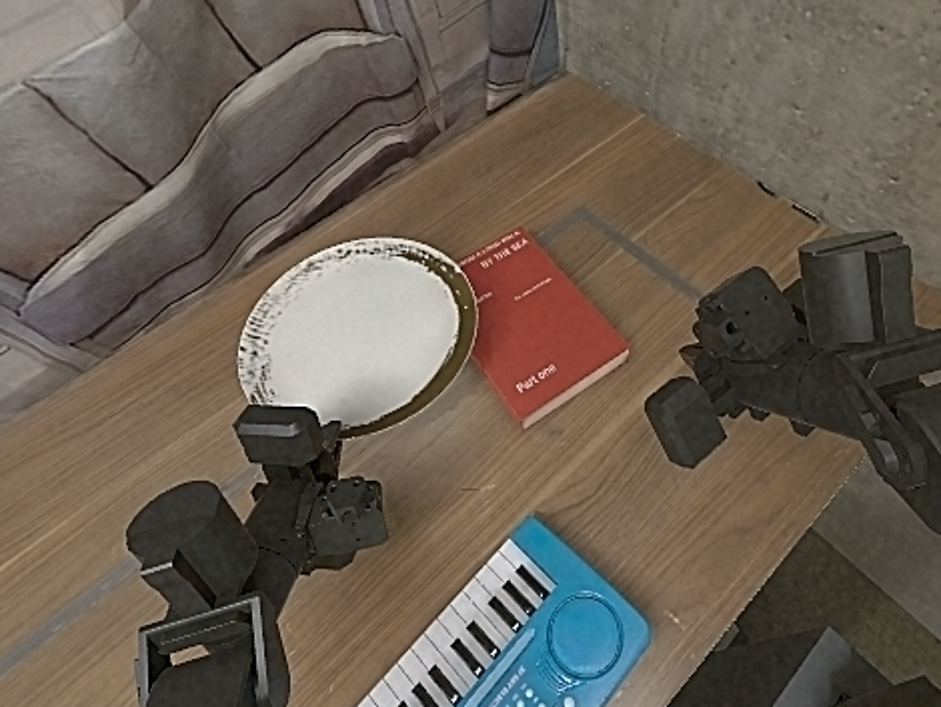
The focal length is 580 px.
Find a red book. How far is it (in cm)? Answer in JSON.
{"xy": [543, 355], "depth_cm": 69.6}
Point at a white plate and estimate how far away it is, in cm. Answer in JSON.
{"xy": [371, 369], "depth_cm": 62.5}
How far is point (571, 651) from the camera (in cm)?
52.0
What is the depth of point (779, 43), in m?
0.721
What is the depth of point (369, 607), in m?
0.589
